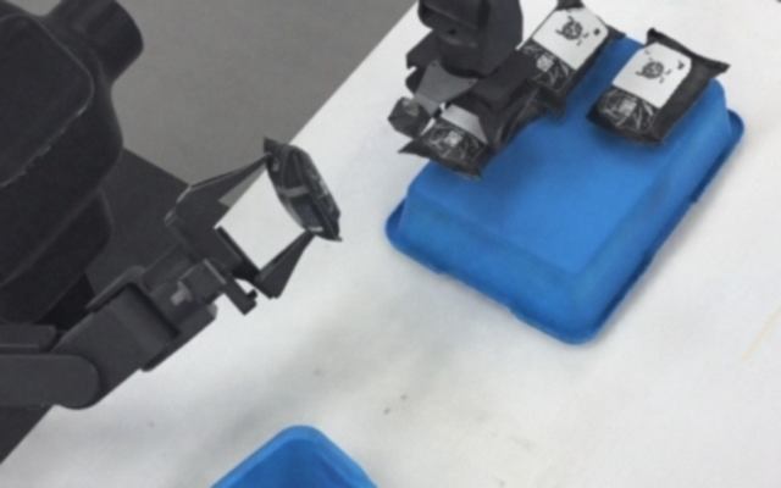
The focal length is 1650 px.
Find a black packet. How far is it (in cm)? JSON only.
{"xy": [670, 90], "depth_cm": 153.7}
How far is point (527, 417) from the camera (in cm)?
149.2
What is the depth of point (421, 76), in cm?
148.9
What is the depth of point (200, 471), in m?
1.48
